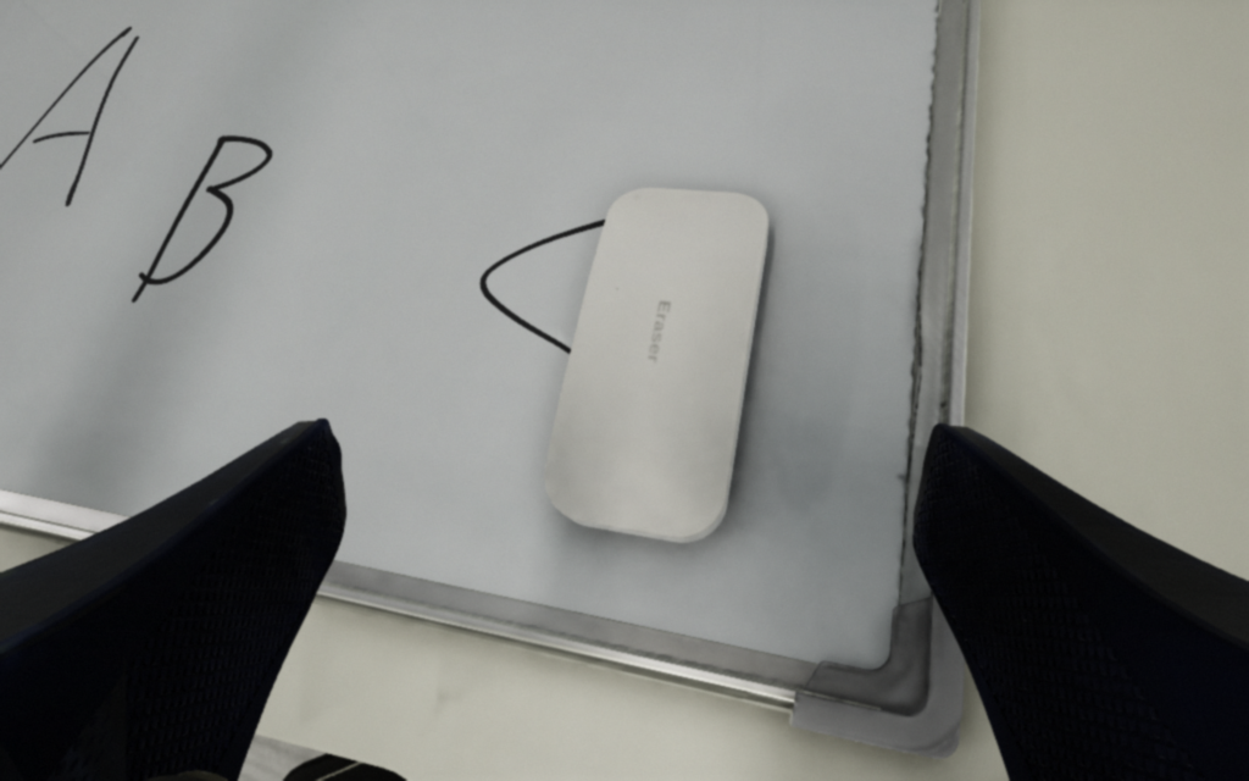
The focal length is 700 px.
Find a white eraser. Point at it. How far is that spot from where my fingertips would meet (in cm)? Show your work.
Where the fingertips would meet: at (629, 468), depth ≈ 12.4 cm
White eraser: at (666, 297), depth ≈ 23.9 cm
Ahead = object depth − fingertip depth = 23.9 − 12.4 = 11.5 cm
Right of the fingertips ≈ 1.4 cm
Down from the fingertips ≈ -4.6 cm
Total distance = √(ahead² + right² + down²) = √(11.5² + 1.4² + (-4.6)²) = 12.5 cm
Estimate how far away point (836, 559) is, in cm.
22.8
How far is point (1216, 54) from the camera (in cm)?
28.8
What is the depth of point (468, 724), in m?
0.242
